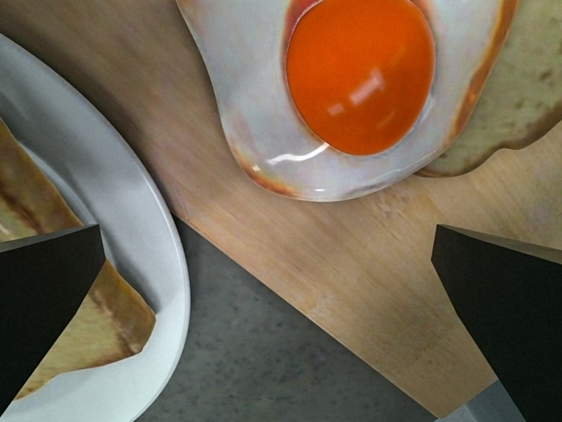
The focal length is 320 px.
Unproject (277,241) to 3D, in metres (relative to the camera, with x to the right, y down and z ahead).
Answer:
(-0.001, 0.012, 0.128)

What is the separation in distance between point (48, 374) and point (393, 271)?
13.7 cm

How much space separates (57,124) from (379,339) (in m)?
0.153

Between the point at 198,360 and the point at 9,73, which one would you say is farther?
the point at 198,360

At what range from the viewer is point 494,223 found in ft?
0.440

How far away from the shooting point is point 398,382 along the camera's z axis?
16.1 centimetres

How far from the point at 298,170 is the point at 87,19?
78 mm

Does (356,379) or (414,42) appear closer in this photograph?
(414,42)

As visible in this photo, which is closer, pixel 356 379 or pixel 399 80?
pixel 399 80

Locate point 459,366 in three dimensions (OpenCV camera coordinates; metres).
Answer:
(0.089, 0.077, 0.161)

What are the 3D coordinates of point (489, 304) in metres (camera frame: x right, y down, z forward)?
(0.040, 0.018, 0.061)

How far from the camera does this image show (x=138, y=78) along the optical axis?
104 millimetres

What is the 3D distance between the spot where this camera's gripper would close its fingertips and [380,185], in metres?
0.044

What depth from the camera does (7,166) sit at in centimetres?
9.3

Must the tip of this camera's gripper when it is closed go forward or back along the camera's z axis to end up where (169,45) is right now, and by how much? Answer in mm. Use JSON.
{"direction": "forward", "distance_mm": 19}

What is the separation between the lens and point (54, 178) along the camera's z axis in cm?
11.9

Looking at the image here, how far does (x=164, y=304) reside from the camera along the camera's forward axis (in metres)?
0.129

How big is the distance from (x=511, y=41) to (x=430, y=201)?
57 mm

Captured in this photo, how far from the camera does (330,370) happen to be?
177 mm

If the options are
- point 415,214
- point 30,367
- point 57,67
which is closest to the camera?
point 30,367

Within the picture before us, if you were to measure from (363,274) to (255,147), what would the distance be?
0.075 m

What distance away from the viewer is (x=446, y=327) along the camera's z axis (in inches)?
5.95

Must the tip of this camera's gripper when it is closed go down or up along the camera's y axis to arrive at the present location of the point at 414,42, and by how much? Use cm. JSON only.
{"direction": "up", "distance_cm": 5.1}

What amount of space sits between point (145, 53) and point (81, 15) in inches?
0.78

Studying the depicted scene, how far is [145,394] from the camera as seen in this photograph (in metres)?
0.144

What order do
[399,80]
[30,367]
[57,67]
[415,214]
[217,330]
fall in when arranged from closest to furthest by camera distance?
[30,367] → [399,80] → [57,67] → [415,214] → [217,330]

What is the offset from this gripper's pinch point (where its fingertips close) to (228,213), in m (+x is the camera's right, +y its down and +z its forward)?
(-0.016, -0.009, 0.040)
